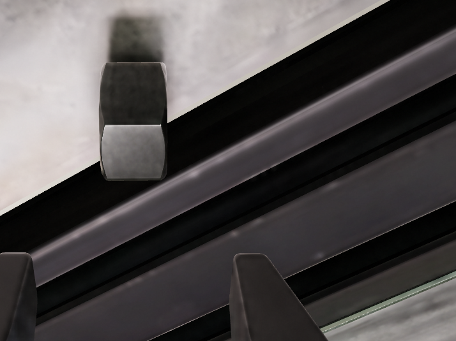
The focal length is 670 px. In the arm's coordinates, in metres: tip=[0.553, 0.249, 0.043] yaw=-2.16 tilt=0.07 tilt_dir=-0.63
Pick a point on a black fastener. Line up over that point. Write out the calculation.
Black fastener: pixel (121, 110)
Where the gripper would land: (136, 161)
Offset right in the image ~ -0.002 m
Offset up in the image ~ 0.008 m
Image right, in the arm's axes = (cos(yaw), sin(yaw)) = (cos(-2.16), sin(-2.16)) = (-0.556, -0.831)
Image up, in the arm's axes = (-sin(yaw), cos(yaw)) = (0.831, -0.556)
Move = offset right * image right + offset up * image up = -0.002 * (-0.556, -0.831) + 0.008 * (0.831, -0.556) = (0.008, -0.003) m
New position = tip + move = (0.553, 0.249) + (0.008, -0.003) = (0.561, 0.246) m
Length of the move = sqrt(0.008**2 + (-0.003)**2) = 0.009 m
Lined up before moving (within 0.02 m)? 0.009 < 0.02, so yes
